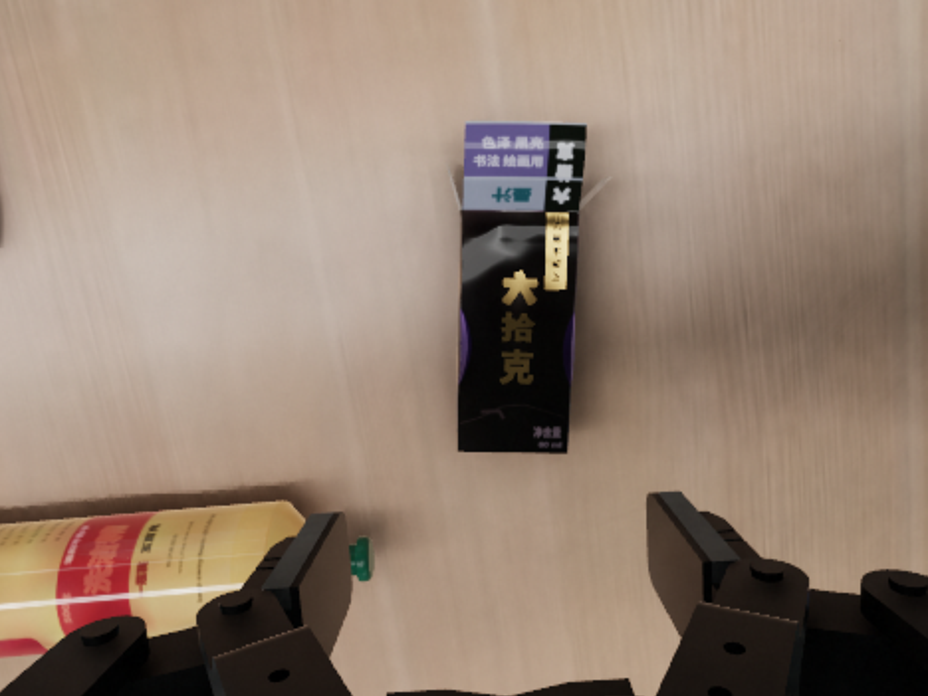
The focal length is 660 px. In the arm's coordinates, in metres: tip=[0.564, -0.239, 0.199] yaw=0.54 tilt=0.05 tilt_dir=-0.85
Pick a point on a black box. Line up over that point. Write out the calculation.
Black box: at (504, 320)
Where the gripper would land: (485, 389)
Offset right in the image: about 0.010 m
Offset up in the image: about 0.031 m
Image right, in the arm's axes = (cos(yaw), sin(yaw)) = (cos(0.54), sin(0.54)) = (0.858, 0.514)
Image up, in the arm's axes = (-sin(yaw), cos(yaw)) = (-0.514, 0.858)
Move = offset right * image right + offset up * image up = 0.010 * (0.858, 0.514) + 0.031 * (-0.514, 0.858) = (-0.007, 0.032) m
Target = tip + move = (0.564, -0.239) + (-0.007, 0.032) = (0.557, -0.207) m
Length of the move = sqrt((-0.007)^2 + 0.032^2) = 0.033 m
Lined up to begin with (within 0.02 m)? 0.033 >= 0.02, so no
